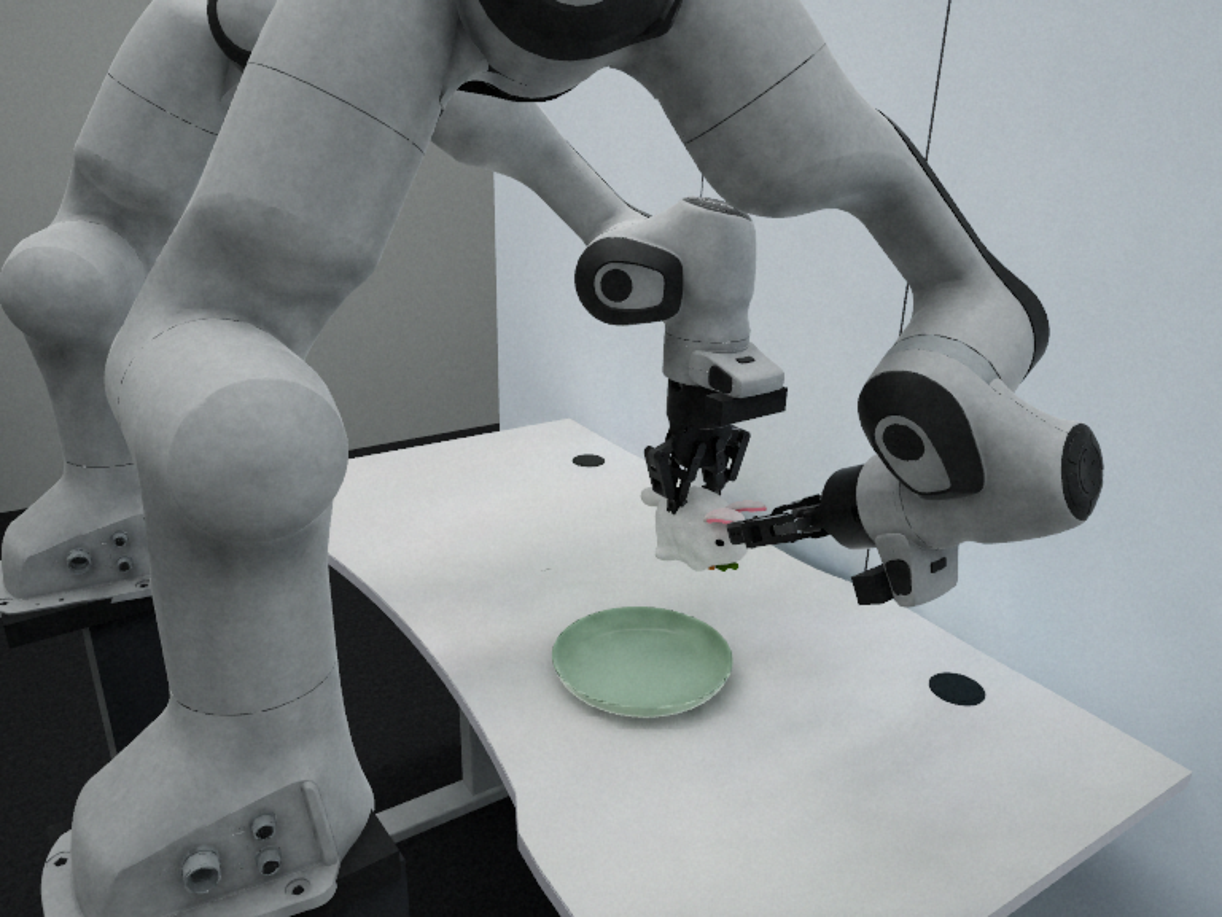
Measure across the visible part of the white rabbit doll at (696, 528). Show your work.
Physical size ≈ 8.8 cm
Opposite edges: (687, 566), (706, 488)
Apparent size = √((706 − 687)² + (566 − 488)²) = 80 px
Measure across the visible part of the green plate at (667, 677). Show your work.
Physical size ≈ 20.2 cm
Opposite edges: (552, 662), (733, 662)
Apparent size = 733 − 552 = 181 px
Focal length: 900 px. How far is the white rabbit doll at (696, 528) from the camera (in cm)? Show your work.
Depth = focal length × physical size ÷ apparent size = 900 × 8.8 ÷ 80 = 99.0 cm
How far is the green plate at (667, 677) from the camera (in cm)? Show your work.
Depth = focal length × physical size ÷ apparent size = 900 × 20.2 ÷ 181 = 100.4 cm
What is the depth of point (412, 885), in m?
1.67
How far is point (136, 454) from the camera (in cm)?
48.5
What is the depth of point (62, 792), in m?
1.86
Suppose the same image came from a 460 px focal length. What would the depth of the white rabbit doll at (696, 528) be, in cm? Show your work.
Depth = focal length × physical size ÷ apparent size = 460 × 8.8 ÷ 80 = 50.6 cm
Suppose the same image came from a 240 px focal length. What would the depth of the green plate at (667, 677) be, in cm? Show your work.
Depth = focal length × physical size ÷ apparent size = 240 × 20.2 ÷ 181 = 26.8 cm
